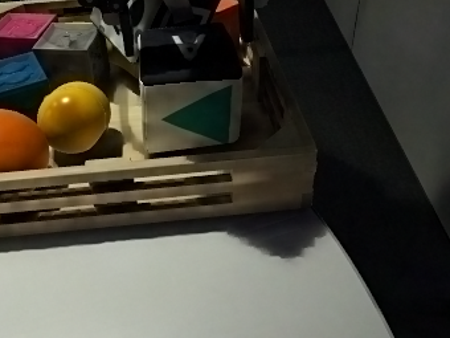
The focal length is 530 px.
10 centimetres wide hole, the patterned cube at <178, 80> pass or not
Answer yes or no.
Answer:
Yes
What's the range from the camera to the small yellow toy fruit at <80, 105>? Answer in a sentence.
Answer:
Seen from the camera, the small yellow toy fruit at <80, 105> lies at a depth of 40.6 centimetres.
Work out how far the patterned cube at <178, 80> is from the camera's viewpoint. Answer in a sentence.
Answer:
The camera is separated from the patterned cube at <178, 80> by 38.5 centimetres.
